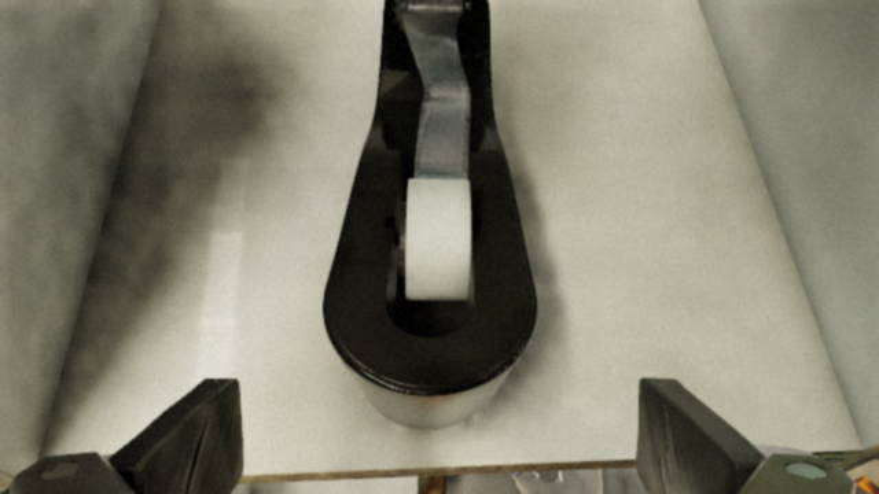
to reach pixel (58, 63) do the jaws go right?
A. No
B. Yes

A

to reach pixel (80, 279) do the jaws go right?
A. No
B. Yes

A

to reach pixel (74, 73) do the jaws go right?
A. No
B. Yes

A

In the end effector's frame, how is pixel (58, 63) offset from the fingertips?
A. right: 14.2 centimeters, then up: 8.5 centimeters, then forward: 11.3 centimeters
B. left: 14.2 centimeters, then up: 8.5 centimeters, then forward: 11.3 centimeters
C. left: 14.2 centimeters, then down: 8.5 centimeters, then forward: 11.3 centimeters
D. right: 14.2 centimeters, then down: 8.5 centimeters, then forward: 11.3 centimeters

B

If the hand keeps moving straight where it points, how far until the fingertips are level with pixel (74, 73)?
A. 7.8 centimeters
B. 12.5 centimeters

B

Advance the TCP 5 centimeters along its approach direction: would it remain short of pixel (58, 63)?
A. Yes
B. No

A

